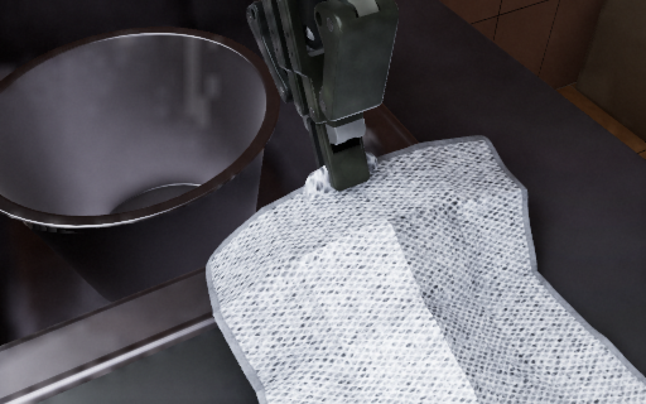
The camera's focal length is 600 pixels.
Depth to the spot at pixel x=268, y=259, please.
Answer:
~0.287 m.
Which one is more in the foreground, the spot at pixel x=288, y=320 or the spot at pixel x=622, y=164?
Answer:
The spot at pixel x=288, y=320.
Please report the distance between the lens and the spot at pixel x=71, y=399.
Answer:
~0.286 m.
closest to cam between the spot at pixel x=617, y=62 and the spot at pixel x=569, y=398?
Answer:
The spot at pixel x=569, y=398.
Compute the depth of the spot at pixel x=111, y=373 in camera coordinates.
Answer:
~0.295 m.
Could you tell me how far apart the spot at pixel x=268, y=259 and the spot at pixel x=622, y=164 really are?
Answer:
~0.246 m.
